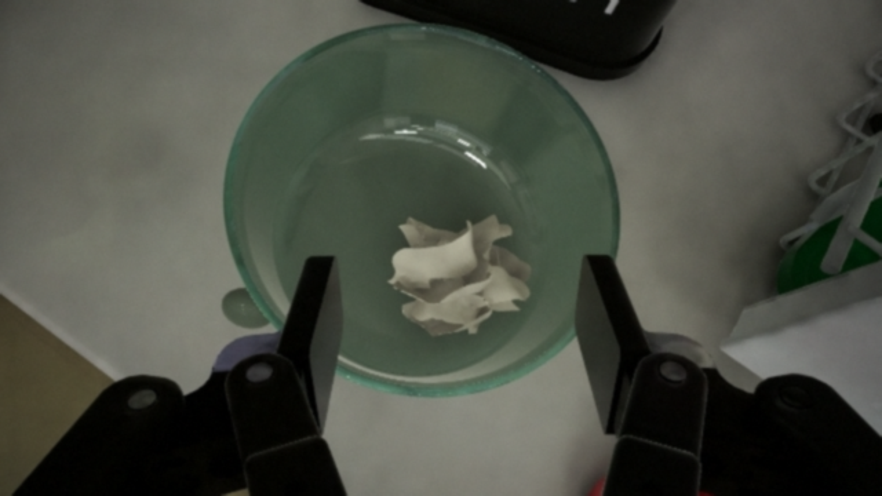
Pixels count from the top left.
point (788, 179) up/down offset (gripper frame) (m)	down by 0.062
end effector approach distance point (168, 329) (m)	0.087
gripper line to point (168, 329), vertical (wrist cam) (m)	down by 0.084
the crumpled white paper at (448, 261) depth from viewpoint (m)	0.248
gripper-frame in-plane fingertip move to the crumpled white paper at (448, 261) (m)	left by 0.001; down by 0.043
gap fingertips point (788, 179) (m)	0.268
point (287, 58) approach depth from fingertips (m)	0.196
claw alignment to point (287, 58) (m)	left by 0.081; up by 0.001
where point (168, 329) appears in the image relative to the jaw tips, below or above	below
